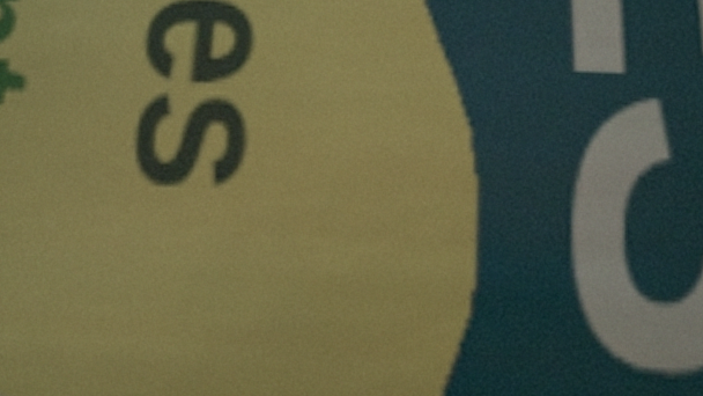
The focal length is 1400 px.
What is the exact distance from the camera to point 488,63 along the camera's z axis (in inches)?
4.08

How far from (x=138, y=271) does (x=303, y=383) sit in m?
0.014

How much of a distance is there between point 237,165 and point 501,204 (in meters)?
0.019

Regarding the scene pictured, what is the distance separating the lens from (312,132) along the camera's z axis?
0.102 m

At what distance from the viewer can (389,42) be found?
0.104 metres

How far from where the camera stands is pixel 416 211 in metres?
0.100

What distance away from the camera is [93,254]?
10.0 cm

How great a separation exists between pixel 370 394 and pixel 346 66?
0.95 inches

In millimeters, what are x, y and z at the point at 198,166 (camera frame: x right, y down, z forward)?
(-11, -2, 101)

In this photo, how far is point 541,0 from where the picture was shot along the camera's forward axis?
0.349 ft

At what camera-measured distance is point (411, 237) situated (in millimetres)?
100

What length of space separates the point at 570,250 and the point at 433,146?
0.041 feet

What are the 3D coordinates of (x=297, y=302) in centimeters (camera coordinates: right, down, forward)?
(-0.4, 0.7, 9.9)

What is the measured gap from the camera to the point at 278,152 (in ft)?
0.332

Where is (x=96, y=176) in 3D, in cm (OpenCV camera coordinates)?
(-1.8, -0.2, 10.1)

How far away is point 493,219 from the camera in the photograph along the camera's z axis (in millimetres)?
100
